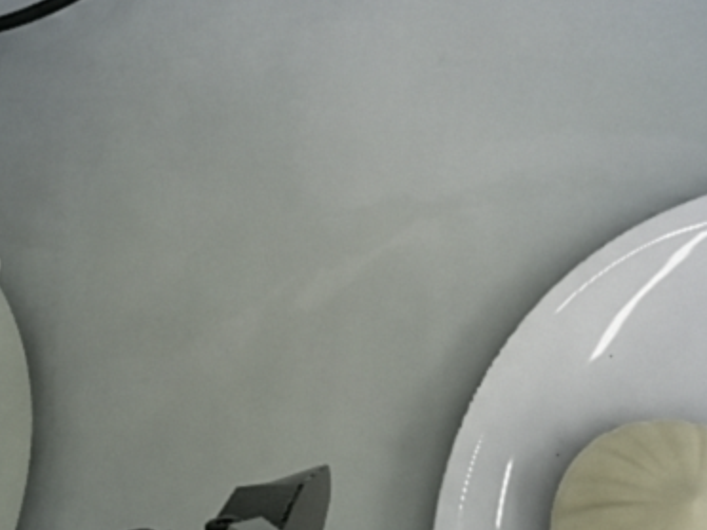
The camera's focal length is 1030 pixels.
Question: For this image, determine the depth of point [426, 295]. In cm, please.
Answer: 40.9 cm.

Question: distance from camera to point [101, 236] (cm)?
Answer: 44.1 cm.

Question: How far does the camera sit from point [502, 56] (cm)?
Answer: 45.6 cm.

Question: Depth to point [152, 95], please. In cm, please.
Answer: 47.0 cm.

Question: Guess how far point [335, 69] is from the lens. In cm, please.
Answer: 46.4 cm.

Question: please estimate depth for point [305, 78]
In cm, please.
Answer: 46.4 cm.

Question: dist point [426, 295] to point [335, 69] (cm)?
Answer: 11.9 cm.

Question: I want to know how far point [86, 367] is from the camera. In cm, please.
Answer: 41.5 cm.

